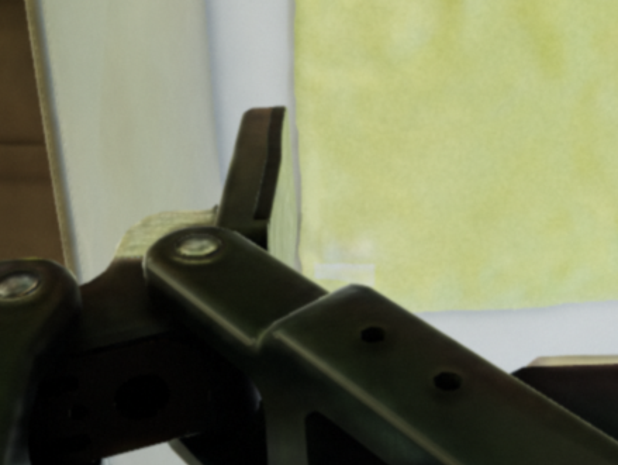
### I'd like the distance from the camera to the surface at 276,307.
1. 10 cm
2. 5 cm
1

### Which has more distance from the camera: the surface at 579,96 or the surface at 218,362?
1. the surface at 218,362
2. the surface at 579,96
2

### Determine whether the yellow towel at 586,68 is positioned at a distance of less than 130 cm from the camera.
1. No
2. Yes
2

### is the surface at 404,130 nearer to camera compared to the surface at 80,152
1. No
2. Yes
1

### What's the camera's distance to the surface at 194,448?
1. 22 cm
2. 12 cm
2

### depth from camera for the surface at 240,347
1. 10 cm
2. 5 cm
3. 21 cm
1

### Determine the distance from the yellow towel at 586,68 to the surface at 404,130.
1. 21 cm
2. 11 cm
2

